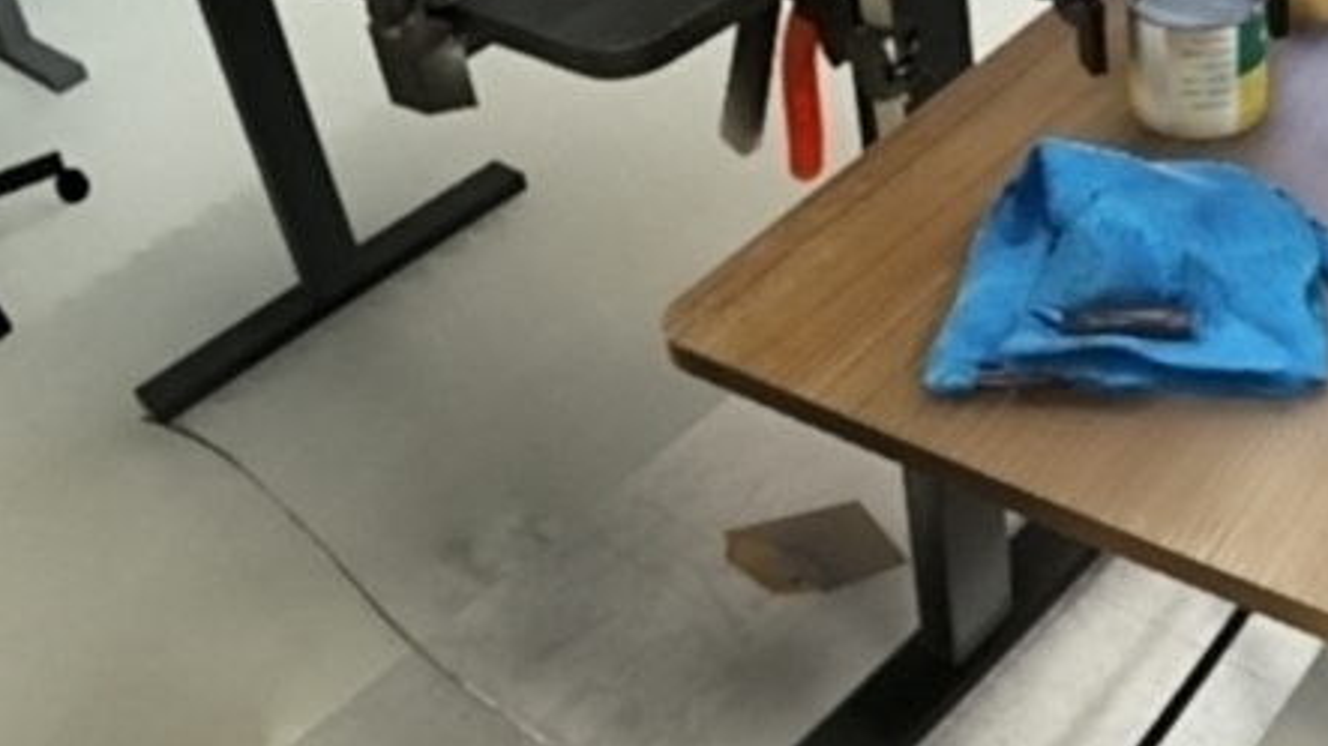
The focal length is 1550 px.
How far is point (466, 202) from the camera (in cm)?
205.2
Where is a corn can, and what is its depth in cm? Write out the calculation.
Location: (1203, 94)
Edge pixels: (1130, 73), (1265, 73)
Apparent size = 1265 - 1130 = 135 px
Real size ~ 6.2 cm
Depth = focal length * real size / apparent size = 1550 * 6.2 / 135 = 71.2 cm
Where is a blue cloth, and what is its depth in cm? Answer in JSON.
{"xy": [1209, 253], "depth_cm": 56.2}
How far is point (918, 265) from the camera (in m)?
0.637
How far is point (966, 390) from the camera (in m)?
0.561
